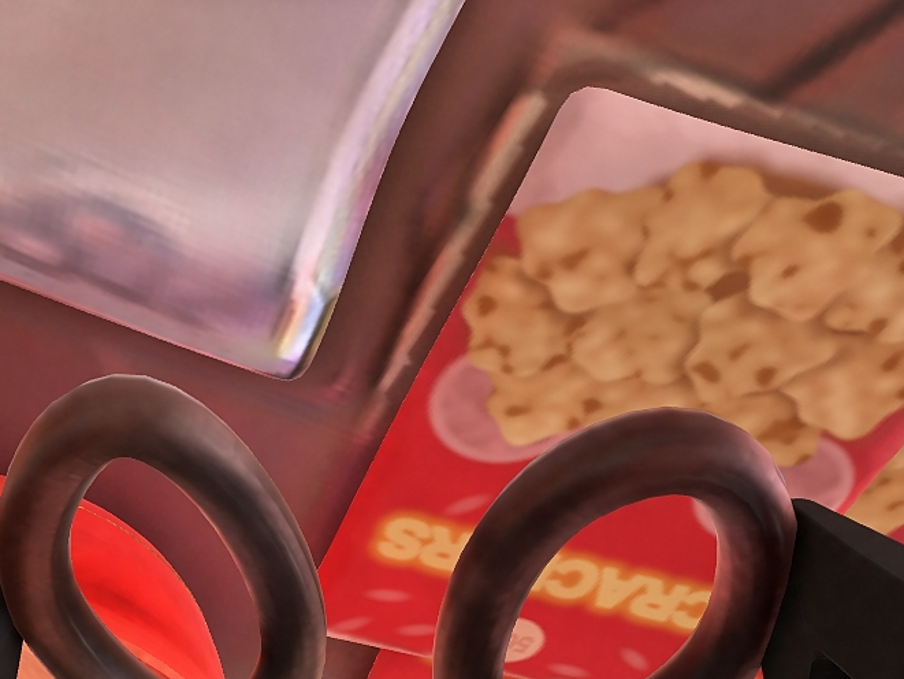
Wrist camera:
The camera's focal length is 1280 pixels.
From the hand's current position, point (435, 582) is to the right.
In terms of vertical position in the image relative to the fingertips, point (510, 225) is further up.
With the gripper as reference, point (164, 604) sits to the left.
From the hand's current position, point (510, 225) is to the right.
